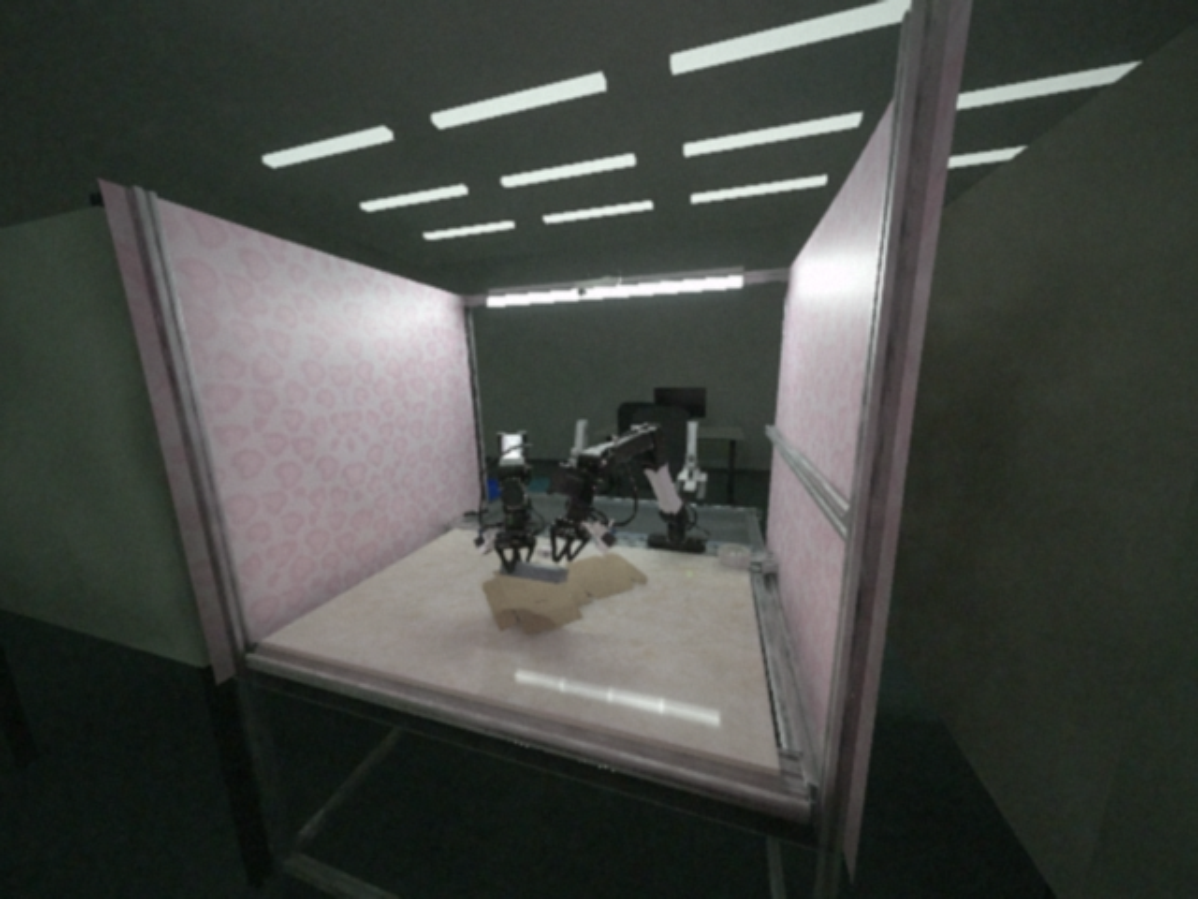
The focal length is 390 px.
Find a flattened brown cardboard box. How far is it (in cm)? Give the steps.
Position in the image: (521, 592)
Endpoints: (488, 605), (647, 581)
Apparent size = √((647 − 488)² + (605 − 581)²) = 161 px
Real size ≈ 44.2 cm
Depth = focal length × real size / apparent size = 390 × 44.2 / 161 = 107.1 cm
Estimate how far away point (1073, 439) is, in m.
0.496
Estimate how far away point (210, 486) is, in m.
0.829
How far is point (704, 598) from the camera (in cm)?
104.6
